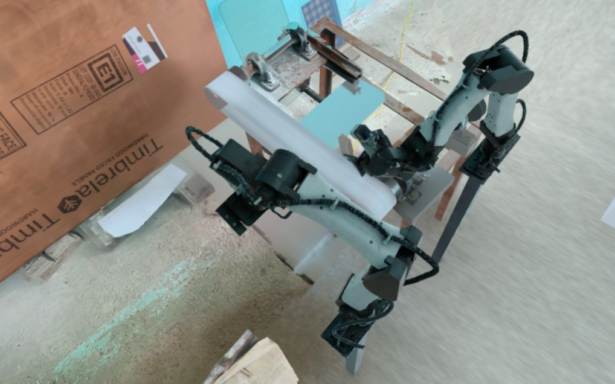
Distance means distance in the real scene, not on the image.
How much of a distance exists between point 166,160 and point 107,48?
28.24 inches

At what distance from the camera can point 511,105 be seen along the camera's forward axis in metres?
1.058

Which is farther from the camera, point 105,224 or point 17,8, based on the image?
point 105,224

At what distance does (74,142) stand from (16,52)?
45.6 centimetres

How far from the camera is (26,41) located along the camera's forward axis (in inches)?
60.22

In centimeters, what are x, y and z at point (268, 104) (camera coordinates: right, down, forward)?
(-12.7, -28.5, 144.4)

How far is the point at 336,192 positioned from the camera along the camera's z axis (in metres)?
0.679

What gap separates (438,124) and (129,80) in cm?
142.4

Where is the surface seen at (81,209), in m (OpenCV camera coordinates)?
(-1.090, 0.086, 2.133)

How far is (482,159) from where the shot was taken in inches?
49.79

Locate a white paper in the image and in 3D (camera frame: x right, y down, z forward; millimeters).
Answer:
(122, 220), at (-911, 139, 2184)

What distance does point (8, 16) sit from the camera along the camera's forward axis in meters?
1.448

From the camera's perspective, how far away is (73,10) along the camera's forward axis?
157.8 cm

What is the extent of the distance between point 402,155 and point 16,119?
1.462 metres

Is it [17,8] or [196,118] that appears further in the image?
[196,118]

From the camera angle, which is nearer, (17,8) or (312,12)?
(17,8)

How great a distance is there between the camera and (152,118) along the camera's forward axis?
2110 millimetres

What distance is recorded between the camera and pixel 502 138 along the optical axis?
1.173 metres
